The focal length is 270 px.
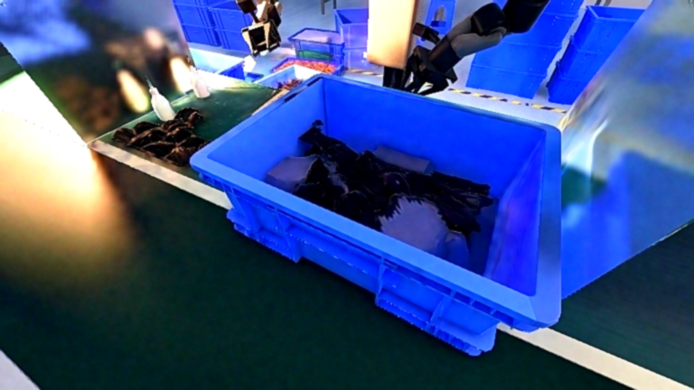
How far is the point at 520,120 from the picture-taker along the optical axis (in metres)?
0.401

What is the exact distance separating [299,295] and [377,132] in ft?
1.095

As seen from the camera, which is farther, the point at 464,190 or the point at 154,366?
the point at 464,190

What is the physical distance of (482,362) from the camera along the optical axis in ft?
1.039

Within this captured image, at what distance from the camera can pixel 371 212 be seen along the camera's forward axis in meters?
0.396

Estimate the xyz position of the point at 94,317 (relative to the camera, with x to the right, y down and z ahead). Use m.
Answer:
(-0.337, 0.163, 0.355)

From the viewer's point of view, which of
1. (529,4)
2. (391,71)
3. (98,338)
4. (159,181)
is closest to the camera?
(98,338)

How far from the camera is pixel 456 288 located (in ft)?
0.745

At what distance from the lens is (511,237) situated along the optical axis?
337 millimetres

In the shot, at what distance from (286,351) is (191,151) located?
18.24 inches

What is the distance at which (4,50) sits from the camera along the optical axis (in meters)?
1.012

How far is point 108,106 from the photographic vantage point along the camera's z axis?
62.8 centimetres

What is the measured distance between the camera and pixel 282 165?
47.1 cm

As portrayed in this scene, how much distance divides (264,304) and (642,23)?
677 millimetres

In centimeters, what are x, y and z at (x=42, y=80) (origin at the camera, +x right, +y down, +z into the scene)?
(-59.3, -22.2, 51.7)

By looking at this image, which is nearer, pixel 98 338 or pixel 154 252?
pixel 98 338

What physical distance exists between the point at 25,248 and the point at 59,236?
0.044 m
